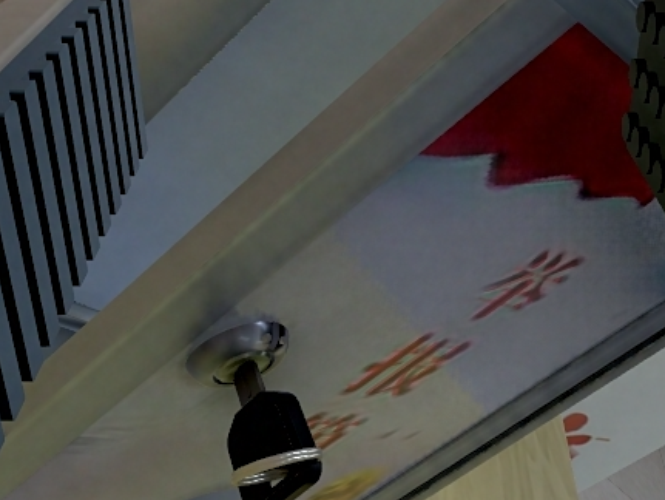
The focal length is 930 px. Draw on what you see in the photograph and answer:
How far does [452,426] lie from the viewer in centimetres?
29.6

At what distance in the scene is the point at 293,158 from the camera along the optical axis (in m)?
0.149

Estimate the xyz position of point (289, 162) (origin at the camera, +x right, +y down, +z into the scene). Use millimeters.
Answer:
(-7, -14, 150)

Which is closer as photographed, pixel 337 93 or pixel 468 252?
pixel 468 252

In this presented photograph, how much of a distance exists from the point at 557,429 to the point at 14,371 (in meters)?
0.635

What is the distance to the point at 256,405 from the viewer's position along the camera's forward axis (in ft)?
0.607

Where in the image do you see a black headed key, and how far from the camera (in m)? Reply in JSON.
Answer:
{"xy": [273, 451], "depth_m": 0.181}

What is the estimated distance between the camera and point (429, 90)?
0.139 metres

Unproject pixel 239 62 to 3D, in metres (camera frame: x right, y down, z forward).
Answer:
(-0.028, -0.057, 0.285)

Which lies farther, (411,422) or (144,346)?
(411,422)

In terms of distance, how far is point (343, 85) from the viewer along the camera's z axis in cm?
30.0

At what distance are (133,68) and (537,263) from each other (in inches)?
5.41

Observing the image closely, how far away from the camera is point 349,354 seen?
0.217 m

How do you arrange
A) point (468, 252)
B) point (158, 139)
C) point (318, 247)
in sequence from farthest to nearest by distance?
point (158, 139), point (468, 252), point (318, 247)

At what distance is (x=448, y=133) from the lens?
0.508 feet

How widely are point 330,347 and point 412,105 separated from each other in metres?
0.083

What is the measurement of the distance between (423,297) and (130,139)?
0.120m

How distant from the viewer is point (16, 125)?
65mm
